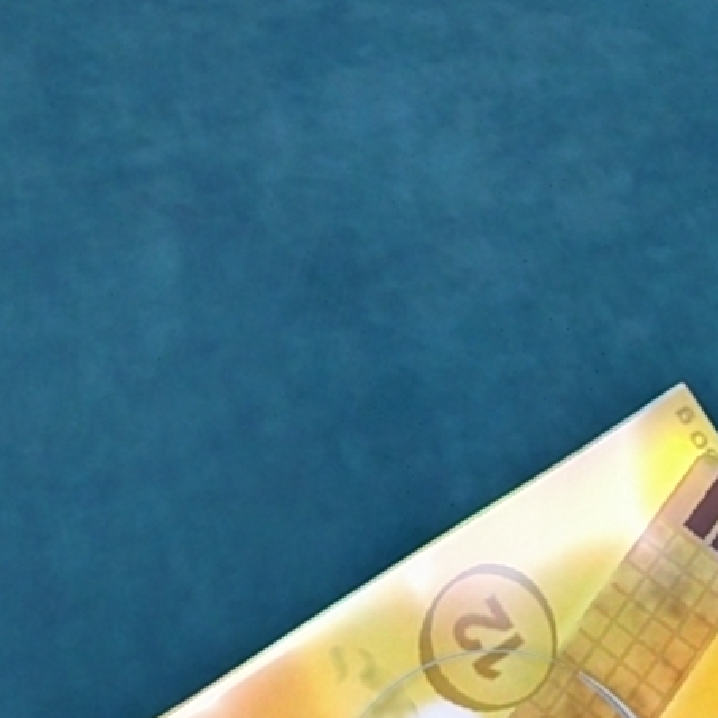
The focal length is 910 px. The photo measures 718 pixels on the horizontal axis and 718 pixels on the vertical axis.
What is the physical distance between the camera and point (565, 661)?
15.7 cm

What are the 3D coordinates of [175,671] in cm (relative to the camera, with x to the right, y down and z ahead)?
(-3.8, 6.5, 19.0)

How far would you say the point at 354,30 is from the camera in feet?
0.739

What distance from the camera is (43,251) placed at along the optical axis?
21.6 centimetres

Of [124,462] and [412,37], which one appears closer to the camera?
[124,462]

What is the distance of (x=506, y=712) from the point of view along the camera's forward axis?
155mm

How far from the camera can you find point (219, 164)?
8.61 inches

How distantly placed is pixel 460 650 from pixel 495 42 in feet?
0.471

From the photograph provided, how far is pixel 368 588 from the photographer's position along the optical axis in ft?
0.529

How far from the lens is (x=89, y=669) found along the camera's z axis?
7.53 inches

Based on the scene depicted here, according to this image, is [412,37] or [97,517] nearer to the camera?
[97,517]

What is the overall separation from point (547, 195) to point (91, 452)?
0.118 metres

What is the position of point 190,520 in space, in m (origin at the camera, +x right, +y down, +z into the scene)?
(-0.036, 0.035, 0.198)

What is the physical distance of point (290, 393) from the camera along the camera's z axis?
0.203m

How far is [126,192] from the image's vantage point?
8.60 inches

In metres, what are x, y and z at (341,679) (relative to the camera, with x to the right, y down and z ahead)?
(-0.003, 0.056, 0.158)

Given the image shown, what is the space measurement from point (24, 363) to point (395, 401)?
0.274ft

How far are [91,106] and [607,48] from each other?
12.4cm

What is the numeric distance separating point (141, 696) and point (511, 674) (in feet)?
0.262

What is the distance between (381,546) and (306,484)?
21mm

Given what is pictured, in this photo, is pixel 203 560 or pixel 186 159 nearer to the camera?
pixel 203 560
